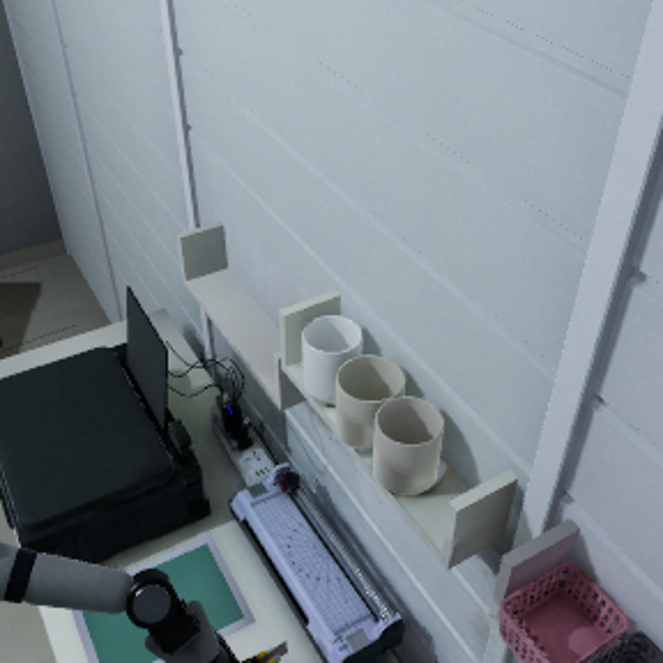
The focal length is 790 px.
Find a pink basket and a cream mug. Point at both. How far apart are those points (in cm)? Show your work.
Pink basket: pixel (567, 629), depth ~ 85.2 cm
Cream mug: pixel (394, 459), depth ~ 95.8 cm
Offset across the image ~ 24.6 cm
Depth offset = 95.8 - 85.2 = 10.6 cm
Straight-line distance = sqrt(offset across the image**2 + depth offset**2) = sqrt(24.6**2 + 10.6**2) = 26.8 cm
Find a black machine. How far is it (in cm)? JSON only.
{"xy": [56, 440], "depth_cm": 143.6}
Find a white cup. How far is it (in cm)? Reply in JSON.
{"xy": [332, 344], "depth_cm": 115.7}
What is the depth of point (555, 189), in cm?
69.2
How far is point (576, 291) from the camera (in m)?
0.711
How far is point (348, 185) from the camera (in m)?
1.024
